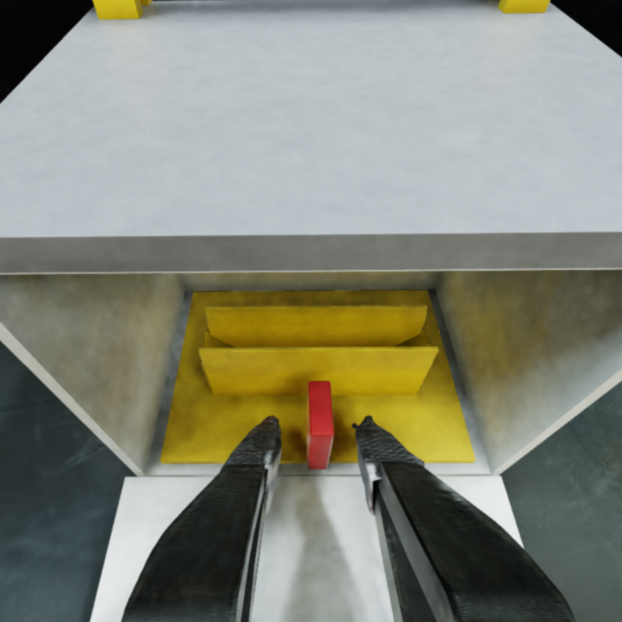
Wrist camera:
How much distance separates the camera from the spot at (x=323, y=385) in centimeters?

13.6 cm

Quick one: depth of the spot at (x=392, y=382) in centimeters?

16.3 cm

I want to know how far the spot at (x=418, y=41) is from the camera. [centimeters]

11.9 cm

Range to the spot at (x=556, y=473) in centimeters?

19.3 cm

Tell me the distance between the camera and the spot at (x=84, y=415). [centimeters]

10.7 cm

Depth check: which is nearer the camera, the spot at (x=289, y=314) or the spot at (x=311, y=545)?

The spot at (x=311, y=545)

